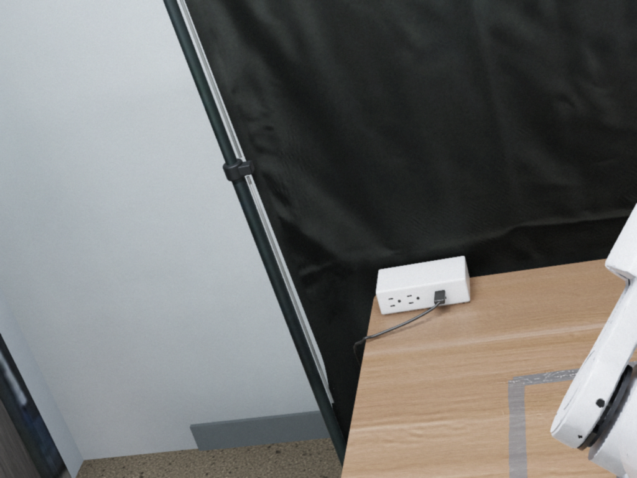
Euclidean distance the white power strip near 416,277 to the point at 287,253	0.2 meters.
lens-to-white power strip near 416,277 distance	1.5 meters.
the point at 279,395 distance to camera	2.7 meters.
